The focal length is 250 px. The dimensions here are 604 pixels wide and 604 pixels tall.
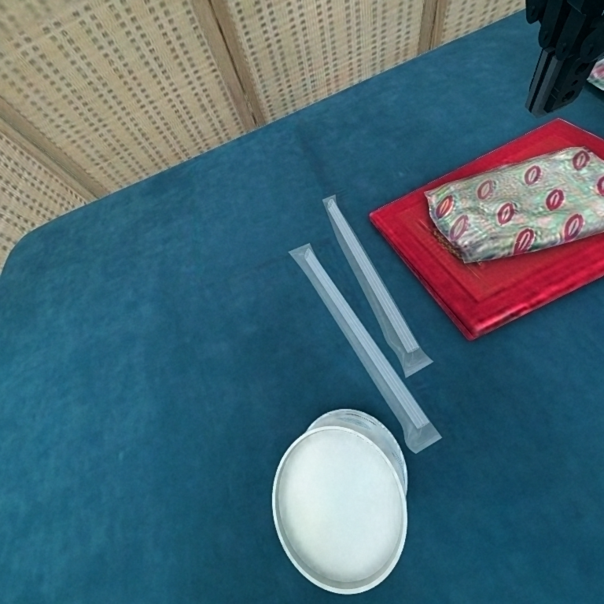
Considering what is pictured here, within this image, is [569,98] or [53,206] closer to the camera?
[569,98]

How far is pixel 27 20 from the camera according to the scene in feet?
1.464

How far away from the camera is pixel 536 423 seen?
0.173 metres

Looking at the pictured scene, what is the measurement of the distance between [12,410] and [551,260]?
55.7 centimetres

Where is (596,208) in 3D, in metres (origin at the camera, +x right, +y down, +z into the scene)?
(0.228, -0.073, 0.194)

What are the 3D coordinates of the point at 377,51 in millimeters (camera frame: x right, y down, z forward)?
(191, -631, 634)

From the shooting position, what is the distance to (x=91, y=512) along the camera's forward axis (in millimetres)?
217

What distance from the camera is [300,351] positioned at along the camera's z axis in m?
0.233

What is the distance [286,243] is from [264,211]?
6.5cm

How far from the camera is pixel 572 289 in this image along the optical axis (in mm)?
193

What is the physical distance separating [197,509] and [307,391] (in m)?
0.125

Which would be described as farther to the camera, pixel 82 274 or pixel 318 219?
pixel 82 274

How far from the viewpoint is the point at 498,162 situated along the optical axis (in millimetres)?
257

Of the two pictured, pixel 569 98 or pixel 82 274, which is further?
pixel 82 274

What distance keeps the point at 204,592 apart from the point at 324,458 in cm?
17.2

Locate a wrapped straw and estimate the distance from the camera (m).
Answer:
(418, 425), 0.181 m

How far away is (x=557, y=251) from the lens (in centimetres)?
20.7

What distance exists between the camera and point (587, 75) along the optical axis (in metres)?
0.152
